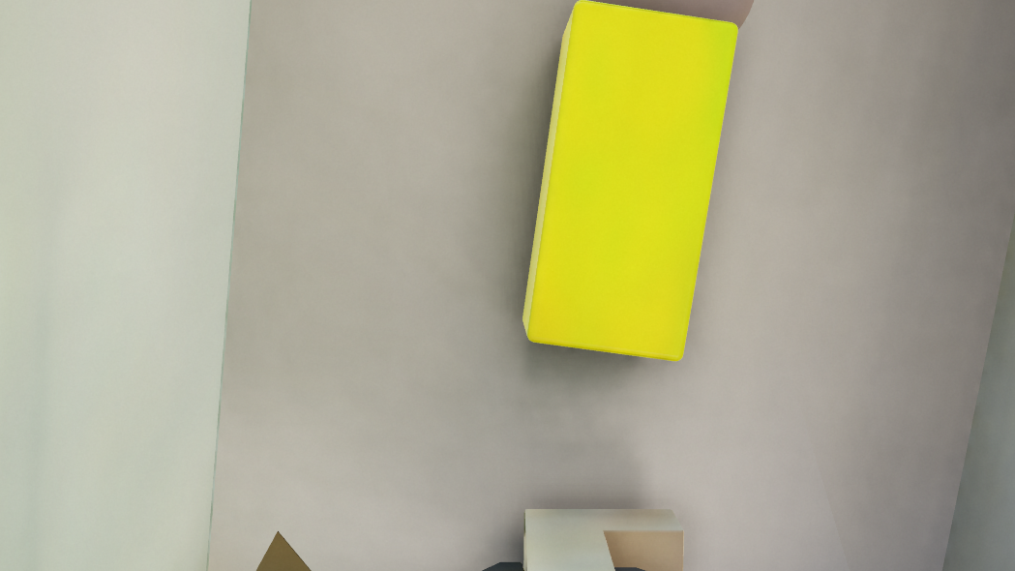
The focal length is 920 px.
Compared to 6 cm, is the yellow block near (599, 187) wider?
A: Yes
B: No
B: No
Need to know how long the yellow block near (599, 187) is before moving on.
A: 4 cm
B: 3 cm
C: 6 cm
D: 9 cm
C: 6 cm
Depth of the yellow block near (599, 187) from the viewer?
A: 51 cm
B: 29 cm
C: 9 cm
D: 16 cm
D: 16 cm
